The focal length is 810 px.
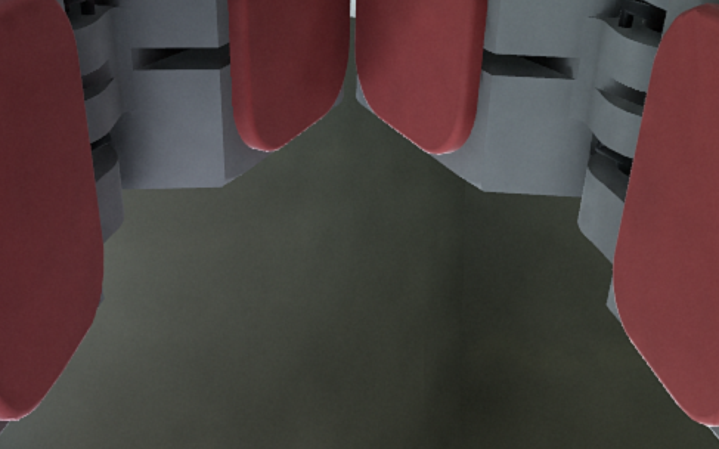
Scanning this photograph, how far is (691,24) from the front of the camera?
6.1 centimetres

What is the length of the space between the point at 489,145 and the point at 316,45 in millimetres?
29

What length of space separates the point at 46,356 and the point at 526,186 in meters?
0.063

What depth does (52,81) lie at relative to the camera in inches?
2.42

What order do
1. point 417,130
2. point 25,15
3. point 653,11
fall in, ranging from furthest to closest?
point 417,130, point 653,11, point 25,15

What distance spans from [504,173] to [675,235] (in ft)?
0.128

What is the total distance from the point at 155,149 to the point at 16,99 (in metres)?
0.043

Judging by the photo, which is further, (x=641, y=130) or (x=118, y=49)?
(x=118, y=49)

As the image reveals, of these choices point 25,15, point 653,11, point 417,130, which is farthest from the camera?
point 417,130

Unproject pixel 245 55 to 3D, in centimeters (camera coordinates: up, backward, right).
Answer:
(2.0, -9.6, -1.4)

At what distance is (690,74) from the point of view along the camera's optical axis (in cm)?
6.2

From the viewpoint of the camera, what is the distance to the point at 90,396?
6.068 feet

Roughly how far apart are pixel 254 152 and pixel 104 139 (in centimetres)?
2.2

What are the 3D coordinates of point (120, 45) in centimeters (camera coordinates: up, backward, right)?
(2.1, -9.2, -2.8)

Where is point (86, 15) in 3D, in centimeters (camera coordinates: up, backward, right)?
(2.3, -8.7, -3.0)

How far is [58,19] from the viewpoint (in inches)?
2.42

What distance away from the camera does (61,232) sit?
0.065 metres

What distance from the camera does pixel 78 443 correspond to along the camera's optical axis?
72.19 inches

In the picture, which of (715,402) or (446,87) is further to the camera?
(446,87)

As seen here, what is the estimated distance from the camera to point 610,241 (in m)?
0.092

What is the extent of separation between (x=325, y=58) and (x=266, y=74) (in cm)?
1.7

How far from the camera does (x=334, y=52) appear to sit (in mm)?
119
